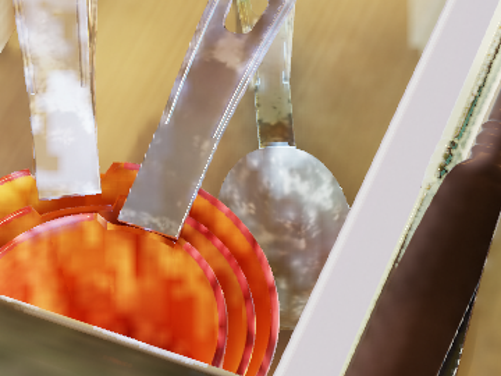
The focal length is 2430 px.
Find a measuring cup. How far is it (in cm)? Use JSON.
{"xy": [59, 107], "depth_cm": 56.4}
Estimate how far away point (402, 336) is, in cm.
56.7
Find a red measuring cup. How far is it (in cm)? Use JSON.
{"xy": [170, 287], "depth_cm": 55.6}
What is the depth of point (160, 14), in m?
0.646
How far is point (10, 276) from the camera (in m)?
0.547
